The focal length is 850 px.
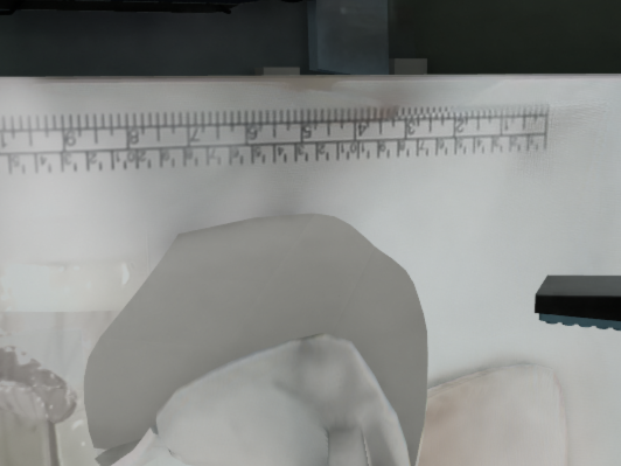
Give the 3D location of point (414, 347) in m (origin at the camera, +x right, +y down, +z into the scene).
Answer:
(0.035, 0.038, 0.280)

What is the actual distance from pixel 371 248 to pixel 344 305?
5.0cm

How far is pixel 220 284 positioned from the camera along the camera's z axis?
32.6cm

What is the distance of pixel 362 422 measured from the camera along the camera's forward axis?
20.0cm

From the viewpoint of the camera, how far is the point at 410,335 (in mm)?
287

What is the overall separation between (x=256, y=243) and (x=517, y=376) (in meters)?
0.168

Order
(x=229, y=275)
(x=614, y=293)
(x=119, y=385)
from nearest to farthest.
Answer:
(x=614, y=293) < (x=119, y=385) < (x=229, y=275)

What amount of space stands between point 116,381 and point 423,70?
940mm

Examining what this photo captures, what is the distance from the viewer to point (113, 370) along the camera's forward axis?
0.280m

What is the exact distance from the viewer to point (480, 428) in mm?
425

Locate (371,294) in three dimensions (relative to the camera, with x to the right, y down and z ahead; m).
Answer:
(0.023, 0.023, 0.317)

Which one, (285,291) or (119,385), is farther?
(285,291)

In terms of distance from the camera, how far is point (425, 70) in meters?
1.151

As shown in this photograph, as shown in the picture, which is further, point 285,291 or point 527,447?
point 527,447

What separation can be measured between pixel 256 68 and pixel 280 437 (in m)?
0.932

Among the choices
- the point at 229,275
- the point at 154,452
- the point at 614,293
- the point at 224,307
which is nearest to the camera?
the point at 614,293

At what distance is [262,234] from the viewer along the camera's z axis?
0.366 meters

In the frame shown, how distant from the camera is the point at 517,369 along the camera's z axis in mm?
440

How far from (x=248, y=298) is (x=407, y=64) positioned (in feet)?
2.880

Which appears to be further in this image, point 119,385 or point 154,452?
point 119,385

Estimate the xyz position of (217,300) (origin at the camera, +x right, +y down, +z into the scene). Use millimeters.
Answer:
(-34, 25, 314)

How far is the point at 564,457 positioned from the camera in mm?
459

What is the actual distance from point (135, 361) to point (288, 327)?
53 millimetres
